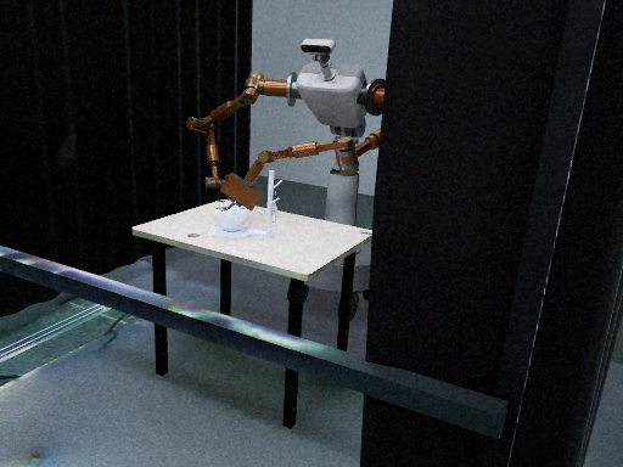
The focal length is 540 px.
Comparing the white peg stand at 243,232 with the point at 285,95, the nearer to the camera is the white peg stand at 243,232.
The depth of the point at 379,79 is 2.4 m.
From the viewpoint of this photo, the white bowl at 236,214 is 2.1 m away.
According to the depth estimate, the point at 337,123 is 2.7 m from the camera.
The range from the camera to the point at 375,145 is 2.2 m.
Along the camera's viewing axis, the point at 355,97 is 2.5 m out.
